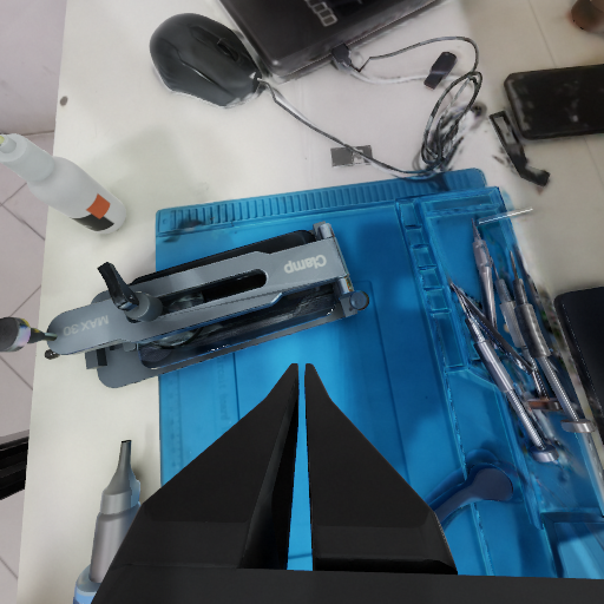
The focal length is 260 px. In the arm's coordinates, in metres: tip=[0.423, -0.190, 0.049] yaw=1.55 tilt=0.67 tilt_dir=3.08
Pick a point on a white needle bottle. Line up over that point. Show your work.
White needle bottle: pixel (85, 197)
Spot straight below the gripper: (303, 366)
Error right in the image ≈ -0.159 m
Error up in the image ≈ 0.123 m
Image right, in the arm's axes = (cos(yaw), sin(yaw)) = (cos(1.55), sin(1.55)) = (0.021, 1.000)
Image up, in the arm's axes = (-sin(yaw), cos(yaw)) = (-1.000, 0.021)
Move = error right × image right + error up × image up = -0.159 × (0.021, 1.000) + 0.123 × (-1.000, 0.021) = (-0.126, -0.156) m
Target = tip + move = (0.423, -0.190) + (-0.126, -0.156) = (0.297, -0.346) m
Distance to move = √((-0.126)² + (-0.156)²) = 0.201 m
Lined up before the move (within 0.02 m)? 0.201 ≥ 0.02, so no
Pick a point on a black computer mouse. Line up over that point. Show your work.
Black computer mouse: pixel (225, 69)
Spot straight below the gripper: (303, 366)
Error right in the image ≈ -0.070 m
Error up in the image ≈ 0.267 m
Image right, in the arm's axes = (cos(yaw), sin(yaw)) = (cos(1.55), sin(1.55)) = (0.021, 1.000)
Image up, in the arm's axes = (-sin(yaw), cos(yaw)) = (-1.000, 0.021)
Move = error right × image right + error up × image up = -0.070 × (0.021, 1.000) + 0.267 × (-1.000, 0.021) = (-0.268, -0.064) m
Target = tip + move = (0.423, -0.190) + (-0.268, -0.064) = (0.155, -0.254) m
Distance to move = √((-0.268)² + (-0.064)²) = 0.276 m
Lined up before the move (within 0.02 m)? 0.276 ≥ 0.02, so no
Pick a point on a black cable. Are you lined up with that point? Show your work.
Black cable: pixel (340, 53)
Spot straight below the gripper: (303, 366)
Error right in the image ≈ 0.037 m
Error up in the image ≈ 0.291 m
Image right, in the arm's axes = (cos(yaw), sin(yaw)) = (cos(1.55), sin(1.55)) = (0.021, 1.000)
Image up, in the arm's axes = (-sin(yaw), cos(yaw)) = (-1.000, 0.021)
Move = error right × image right + error up × image up = 0.037 × (0.021, 1.000) + 0.291 × (-1.000, 0.021) = (-0.290, 0.043) m
Target = tip + move = (0.423, -0.190) + (-0.290, 0.043) = (0.133, -0.147) m
Distance to move = √((-0.290)² + 0.043²) = 0.293 m
Lined up (within 0.02 m)? 0.293 ≥ 0.02, so no
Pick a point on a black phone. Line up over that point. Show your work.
Black phone: pixel (546, 111)
Spot straight below the gripper: (303, 366)
Error right in the image ≈ 0.228 m
Error up in the image ≈ 0.229 m
Image right, in the arm's axes = (cos(yaw), sin(yaw)) = (cos(1.55), sin(1.55)) = (0.021, 1.000)
Image up, in the arm's axes = (-sin(yaw), cos(yaw)) = (-1.000, 0.021)
Move = error right × image right + error up × image up = 0.228 × (0.021, 1.000) + 0.229 × (-1.000, 0.021) = (-0.224, 0.233) m
Target = tip + move = (0.423, -0.190) + (-0.224, 0.233) = (0.199, 0.043) m
Distance to move = √((-0.224)² + 0.233²) = 0.323 m
Lined up before the move (within 0.02 m)? 0.323 ≥ 0.02, so no
